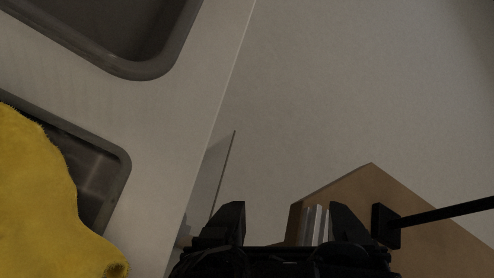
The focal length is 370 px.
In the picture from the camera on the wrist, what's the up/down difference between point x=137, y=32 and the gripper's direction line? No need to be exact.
Up 11 centimetres

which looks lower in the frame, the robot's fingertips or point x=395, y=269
Point x=395, y=269

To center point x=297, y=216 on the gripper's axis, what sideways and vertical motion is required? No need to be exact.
Right 1 centimetre; down 7 centimetres

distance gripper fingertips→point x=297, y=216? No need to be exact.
15 centimetres

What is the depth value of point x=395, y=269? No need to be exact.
44 centimetres

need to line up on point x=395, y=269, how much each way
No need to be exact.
Right 13 centimetres; down 16 centimetres

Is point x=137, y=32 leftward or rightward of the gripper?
Left

